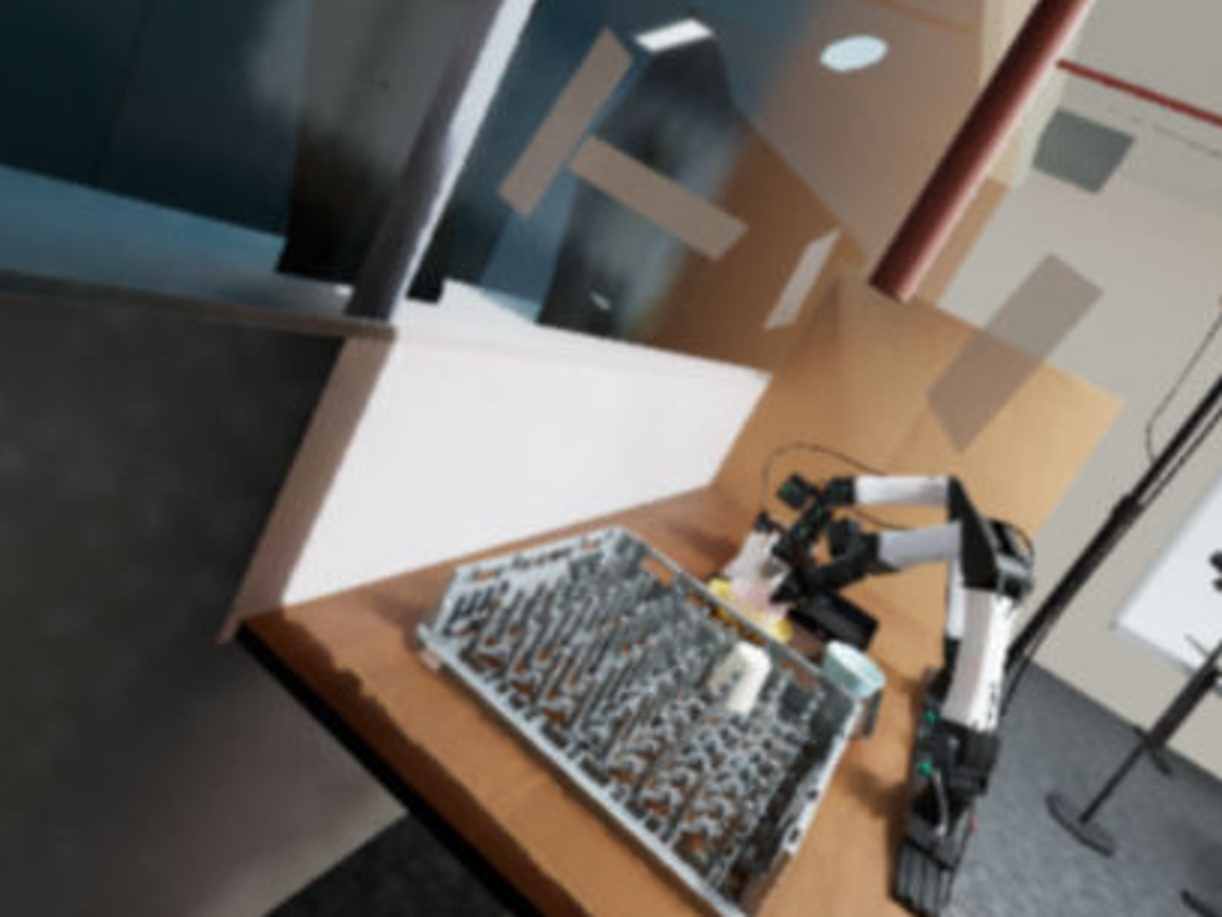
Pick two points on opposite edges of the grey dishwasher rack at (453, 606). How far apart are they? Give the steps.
Actual size: about 51.0 cm
Edges: (452, 569), (805, 827)
Size in the image = sqrt((805 - 452)^2 + (827 - 569)^2) = 437 px
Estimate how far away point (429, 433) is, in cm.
93.3
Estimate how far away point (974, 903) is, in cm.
238.3
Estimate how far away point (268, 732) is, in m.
1.005
